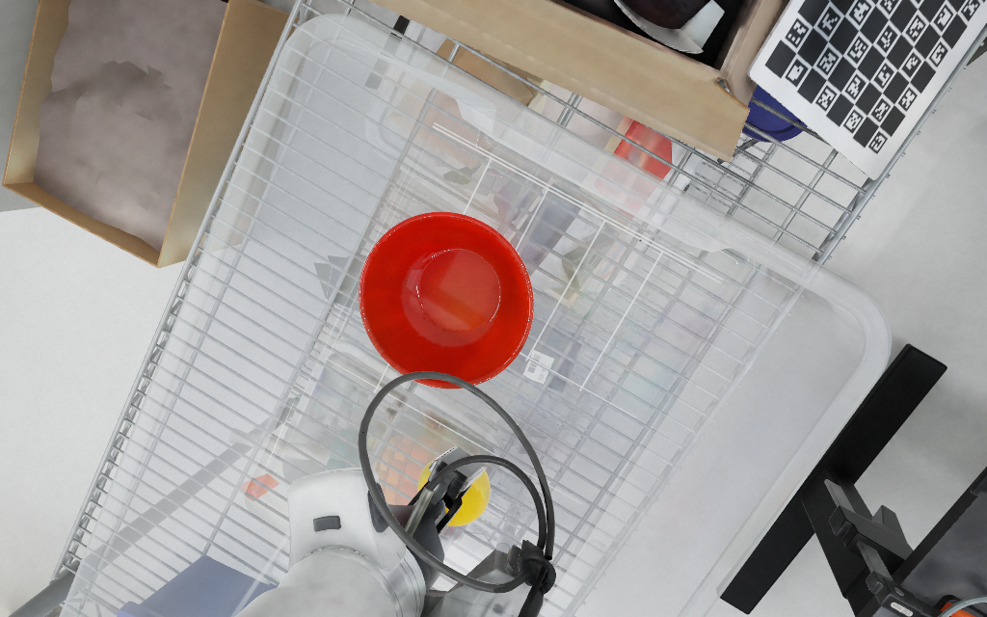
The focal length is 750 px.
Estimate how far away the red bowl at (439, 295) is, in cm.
67.3
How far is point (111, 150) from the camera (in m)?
1.27
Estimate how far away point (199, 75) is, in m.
1.21
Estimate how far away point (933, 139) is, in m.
1.26
